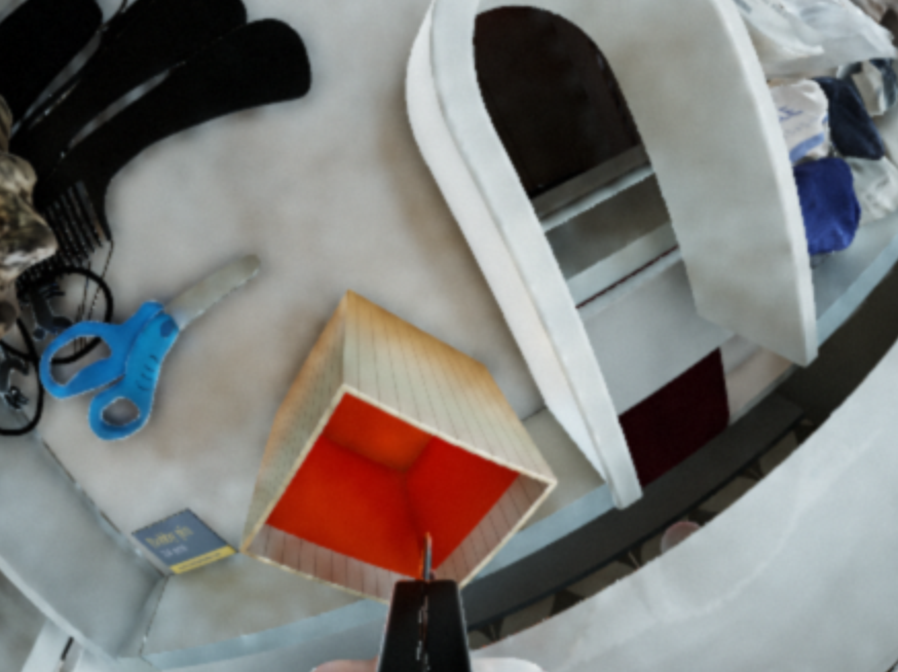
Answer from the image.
Query: Teleop check — nudging the hand 5.8cm forward, would it still be short of the wooden box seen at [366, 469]?
Options: No | Yes
Result: Yes
Query: How far to the left or right of where the gripper is pointing is the wooden box?
Options: 3cm to the right | 3cm to the left
Result: 3cm to the left
